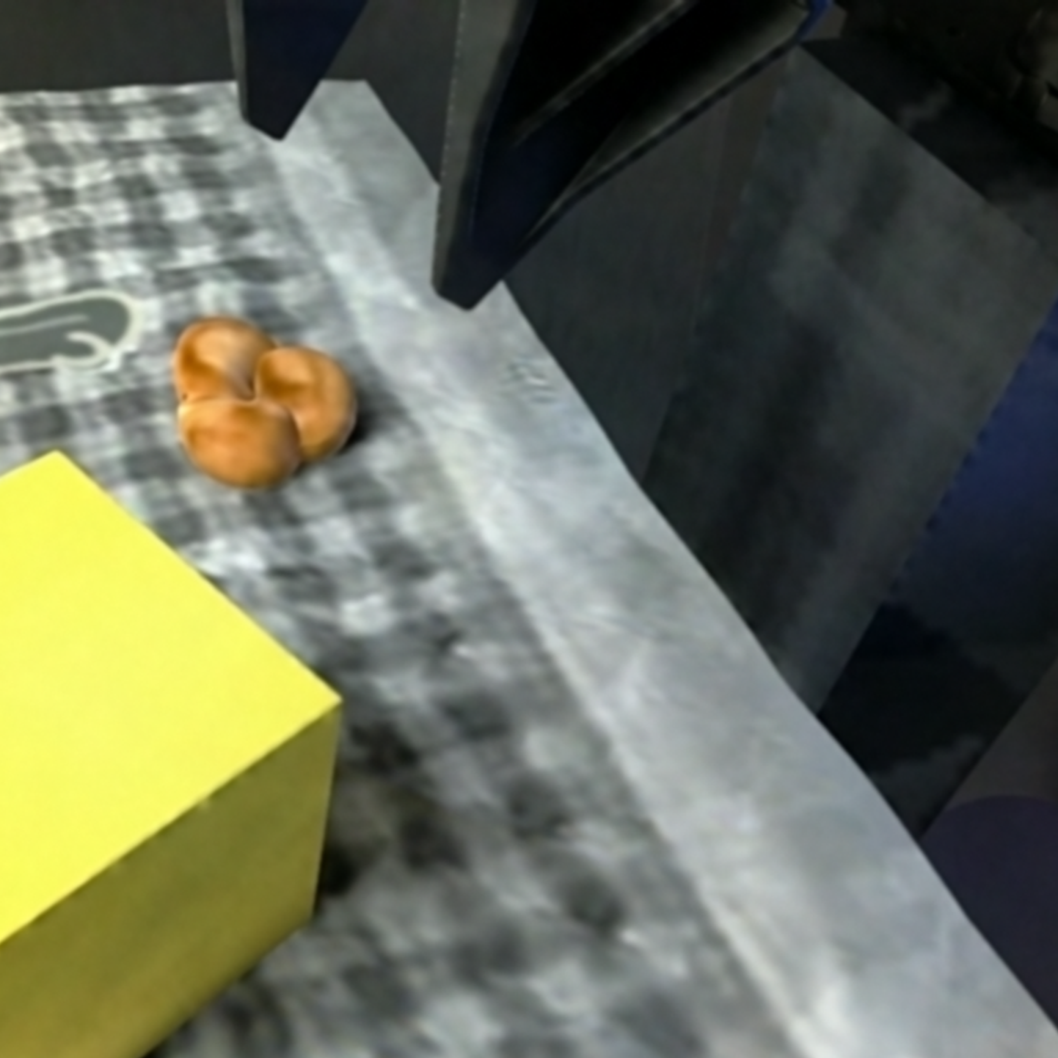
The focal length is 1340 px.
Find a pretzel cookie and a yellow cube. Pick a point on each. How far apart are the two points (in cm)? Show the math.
Pretzel cookie: pixel (288, 397), depth ≈ 28.8 cm
Yellow cube: pixel (91, 774), depth ≈ 16.1 cm
Offset across the image ≈ 6.8 cm
Depth offset = 28.8 - 16.1 = 12.7 cm
Distance = √(offset across the image² + depth offset²) = √(6.8² + 12.7²) = 14.4 cm
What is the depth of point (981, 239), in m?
0.408
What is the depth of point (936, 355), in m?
0.436
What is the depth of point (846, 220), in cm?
45.8
